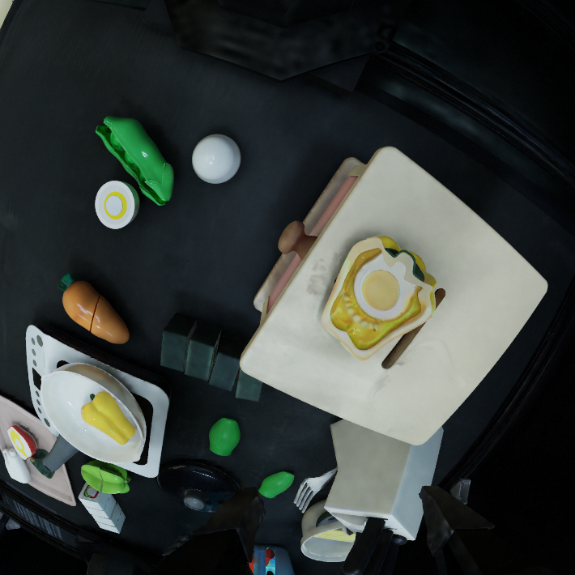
**Question:** The white egg seen at (x=210, y=154) sideways from the fingers: how far in centimetres?
**Answer:** left by 9.2

**Question:** Tell me whether the white pan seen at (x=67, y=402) is left or right of the end effector.
**Answer:** left

**Question:** right of the claw: the dark green block seen at (x=200, y=365)?
**Answer:** no

**Question:** Relative to my gripper, is the point at (x=70, y=193) on the left or the right?
**Answer:** left

**Question:** How far ahead of your fingertips is the dark green block seen at (x=200, y=365), counting only the way the gripper faces in centimetres? Number only.
**Answer:** 14.3

